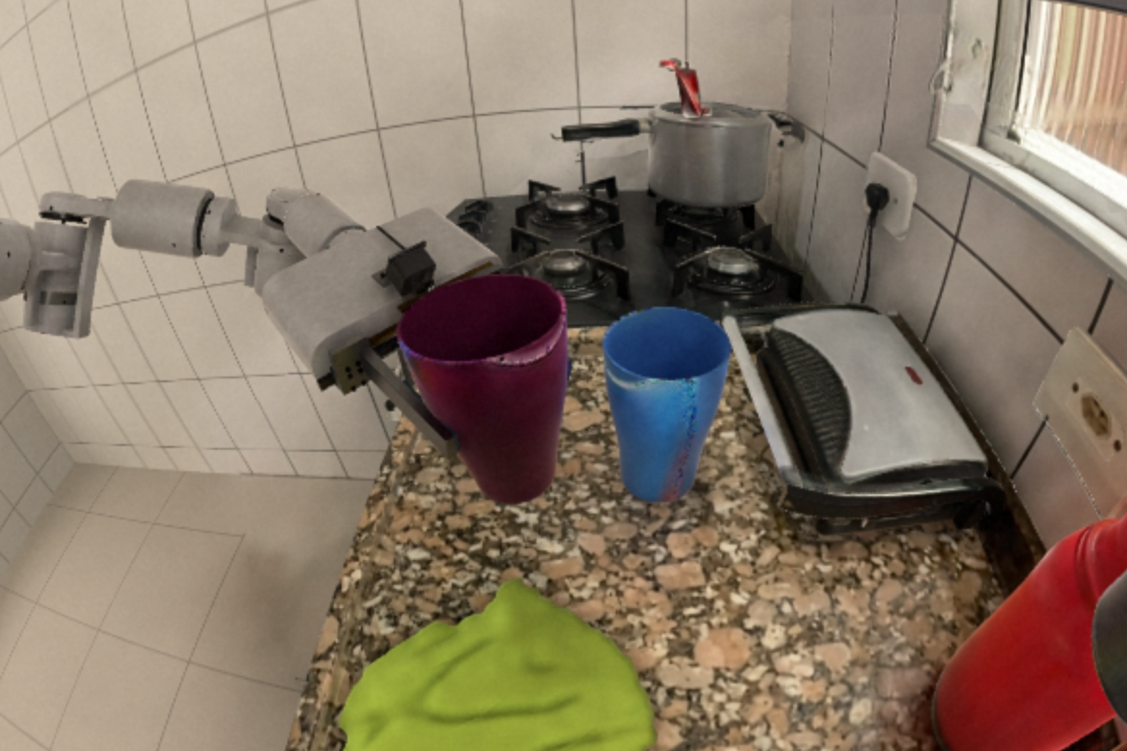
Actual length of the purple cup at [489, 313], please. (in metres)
approx. 0.137m
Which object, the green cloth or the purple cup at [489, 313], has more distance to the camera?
the purple cup
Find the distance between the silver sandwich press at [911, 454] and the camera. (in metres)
approx. 0.345m
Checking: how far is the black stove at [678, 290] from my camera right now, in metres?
approx. 0.655m
